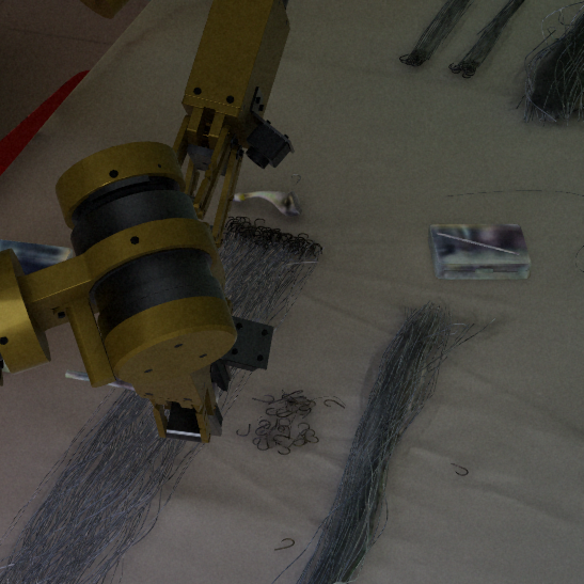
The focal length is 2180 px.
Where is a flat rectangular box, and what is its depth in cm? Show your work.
Location: (474, 266)
Opposite edges: (430, 251), (528, 251)
Apparent span = 528 - 430 = 98 px
True span: about 7.7 cm
Depth = focal length * true span / apparent span = 2180 * 7.7 / 98 = 171.3 cm
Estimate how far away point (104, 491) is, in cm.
148.5
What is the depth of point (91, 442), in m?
1.534
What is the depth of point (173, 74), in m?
2.042
